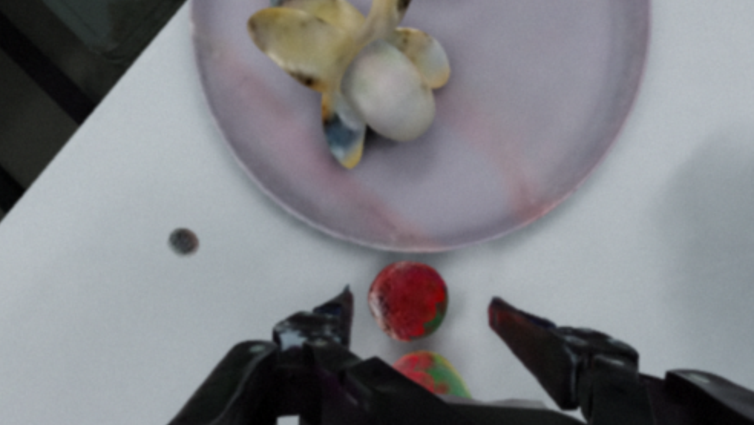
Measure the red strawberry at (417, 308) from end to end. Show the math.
True size ~ 4.4 cm
Endpoints: (380, 271), (438, 328)
Size in the image = sqrt((438 - 380)**2 + (328 - 271)**2) = 81 px
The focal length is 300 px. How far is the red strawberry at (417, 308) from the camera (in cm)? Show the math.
Depth = focal length * true size / size in the image = 300 * 4.4 / 81 = 16.3 cm
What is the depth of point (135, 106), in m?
0.203
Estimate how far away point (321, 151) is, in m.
0.195
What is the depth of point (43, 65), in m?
0.761
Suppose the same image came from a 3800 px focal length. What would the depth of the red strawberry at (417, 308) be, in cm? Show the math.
Depth = focal length * true size / size in the image = 3800 * 4.4 / 81 = 206.4 cm
